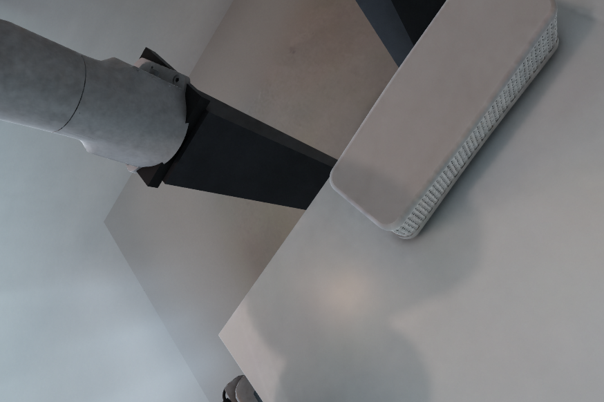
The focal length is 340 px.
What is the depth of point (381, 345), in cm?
34.6
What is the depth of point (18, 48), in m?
0.361
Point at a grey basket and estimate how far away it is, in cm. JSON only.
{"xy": [508, 48], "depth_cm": 27.4}
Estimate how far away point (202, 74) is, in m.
1.740
